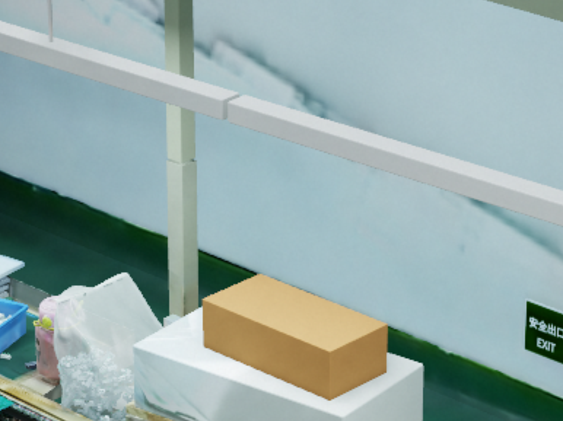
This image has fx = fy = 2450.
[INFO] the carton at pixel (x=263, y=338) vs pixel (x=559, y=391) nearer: the carton at pixel (x=263, y=338)
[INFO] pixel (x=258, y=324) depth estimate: 14.5 ft
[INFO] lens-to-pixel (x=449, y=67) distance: 19.6 ft
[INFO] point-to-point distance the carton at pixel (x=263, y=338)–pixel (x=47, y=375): 1.8 ft
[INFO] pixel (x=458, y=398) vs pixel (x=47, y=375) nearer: pixel (x=47, y=375)
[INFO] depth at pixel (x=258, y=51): 21.1 ft
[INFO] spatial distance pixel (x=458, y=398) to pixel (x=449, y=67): 2.9 ft
